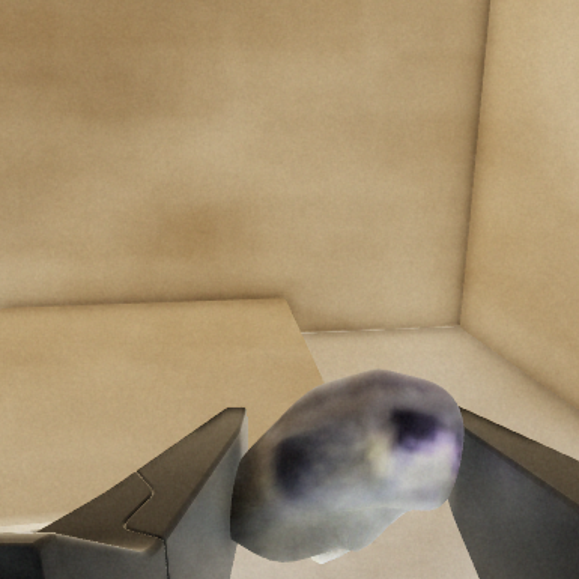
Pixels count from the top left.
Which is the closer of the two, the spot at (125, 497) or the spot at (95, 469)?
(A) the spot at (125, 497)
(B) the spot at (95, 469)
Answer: A
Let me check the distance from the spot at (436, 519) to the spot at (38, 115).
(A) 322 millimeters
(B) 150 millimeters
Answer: A
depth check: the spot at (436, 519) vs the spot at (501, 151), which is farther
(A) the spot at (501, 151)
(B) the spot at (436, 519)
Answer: A
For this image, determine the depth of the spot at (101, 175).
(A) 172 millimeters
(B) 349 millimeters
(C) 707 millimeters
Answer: B
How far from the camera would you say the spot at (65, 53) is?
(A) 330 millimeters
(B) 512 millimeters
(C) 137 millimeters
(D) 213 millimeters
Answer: A
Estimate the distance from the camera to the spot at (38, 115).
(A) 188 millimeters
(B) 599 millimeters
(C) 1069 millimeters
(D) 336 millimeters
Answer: D
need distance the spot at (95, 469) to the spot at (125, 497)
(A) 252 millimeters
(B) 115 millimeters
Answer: B
